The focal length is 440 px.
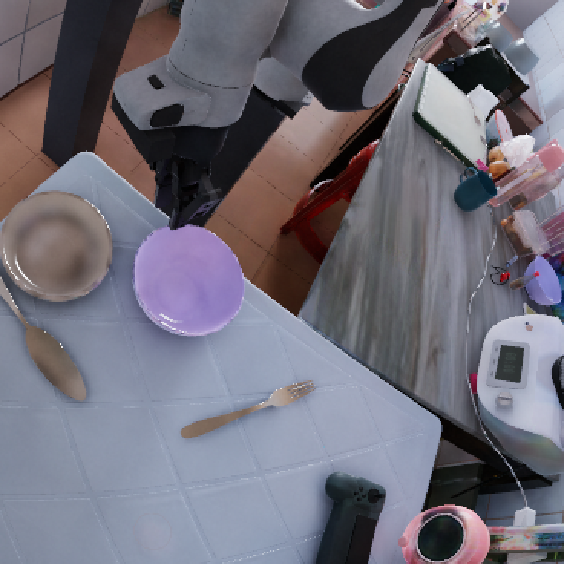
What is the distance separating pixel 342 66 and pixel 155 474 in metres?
0.492

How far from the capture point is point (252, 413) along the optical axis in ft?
1.936

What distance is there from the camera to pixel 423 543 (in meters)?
0.531

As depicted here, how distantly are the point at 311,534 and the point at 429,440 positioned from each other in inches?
11.62

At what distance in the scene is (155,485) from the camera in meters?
0.486

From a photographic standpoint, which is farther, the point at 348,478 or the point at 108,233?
the point at 348,478

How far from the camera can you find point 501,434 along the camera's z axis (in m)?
0.759

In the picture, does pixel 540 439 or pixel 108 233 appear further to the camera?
pixel 540 439

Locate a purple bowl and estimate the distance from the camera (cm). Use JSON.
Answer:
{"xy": [166, 272], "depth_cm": 59.7}

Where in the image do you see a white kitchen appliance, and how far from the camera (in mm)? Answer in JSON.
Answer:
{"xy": [524, 368], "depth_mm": 793}

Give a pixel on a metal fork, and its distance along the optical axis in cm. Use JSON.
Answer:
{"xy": [212, 423], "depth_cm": 55.1}

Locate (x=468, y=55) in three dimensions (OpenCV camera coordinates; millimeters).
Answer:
(849, -1041, 1695)

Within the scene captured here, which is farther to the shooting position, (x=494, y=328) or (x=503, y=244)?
(x=503, y=244)

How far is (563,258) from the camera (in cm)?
118.5

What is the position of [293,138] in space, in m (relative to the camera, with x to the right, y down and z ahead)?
(0.048, -0.683, 2.009)

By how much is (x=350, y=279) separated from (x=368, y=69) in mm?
489

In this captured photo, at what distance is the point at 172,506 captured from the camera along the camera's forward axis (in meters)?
0.485

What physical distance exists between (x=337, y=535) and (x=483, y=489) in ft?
2.295

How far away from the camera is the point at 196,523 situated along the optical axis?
0.490m

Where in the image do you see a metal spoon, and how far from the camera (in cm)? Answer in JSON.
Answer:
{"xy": [66, 368], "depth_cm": 48.3}

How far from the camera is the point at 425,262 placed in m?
0.911
